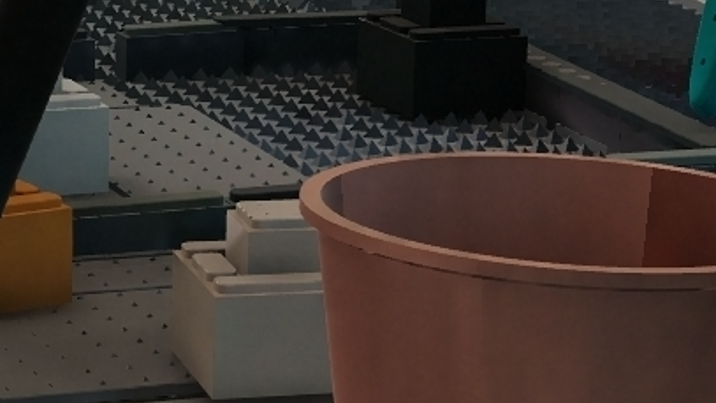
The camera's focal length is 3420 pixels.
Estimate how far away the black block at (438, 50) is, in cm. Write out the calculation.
True size ≈ 4.4 cm
Opposite edges: (357, 50), (527, 50)
Size in pixels = 527 − 357 = 170 px
Depth = focal length × true size / size in pixels = 3420 × 4.4 / 170 = 88.5 cm
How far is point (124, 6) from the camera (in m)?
0.973
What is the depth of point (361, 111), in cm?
85.8
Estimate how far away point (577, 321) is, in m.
0.434
